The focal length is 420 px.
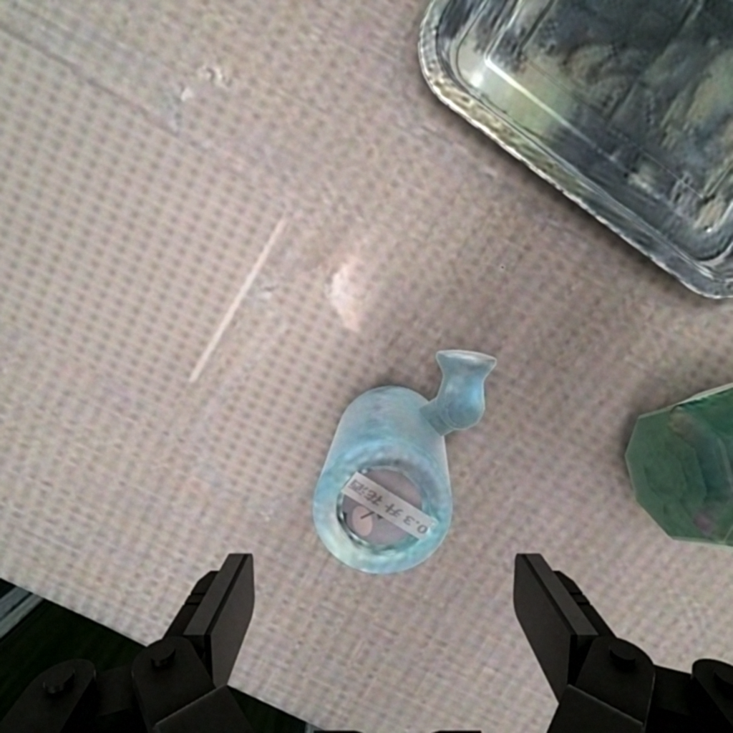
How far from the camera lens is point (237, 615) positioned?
0.121 meters

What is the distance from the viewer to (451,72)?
24.4cm

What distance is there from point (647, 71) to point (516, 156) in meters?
0.099

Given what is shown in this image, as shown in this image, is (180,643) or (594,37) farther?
(594,37)

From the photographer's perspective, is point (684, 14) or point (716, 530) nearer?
point (716, 530)

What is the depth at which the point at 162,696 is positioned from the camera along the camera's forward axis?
83mm

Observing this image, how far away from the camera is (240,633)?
123mm

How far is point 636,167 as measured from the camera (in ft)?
0.851

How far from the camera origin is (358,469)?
0.616 ft

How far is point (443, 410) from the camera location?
22.6cm

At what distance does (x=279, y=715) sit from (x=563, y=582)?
0.719 meters

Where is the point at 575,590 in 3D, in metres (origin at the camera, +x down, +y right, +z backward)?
(0.065, 0.060, -0.122)

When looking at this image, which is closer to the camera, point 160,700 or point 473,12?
point 160,700

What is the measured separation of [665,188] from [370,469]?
9.87 inches

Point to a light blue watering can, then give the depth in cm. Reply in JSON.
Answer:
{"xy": [379, 445], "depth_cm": 18.7}

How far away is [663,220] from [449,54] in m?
0.165

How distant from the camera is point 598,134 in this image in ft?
0.842

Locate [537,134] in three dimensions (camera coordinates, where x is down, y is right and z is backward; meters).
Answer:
(-0.141, 0.104, -0.257)
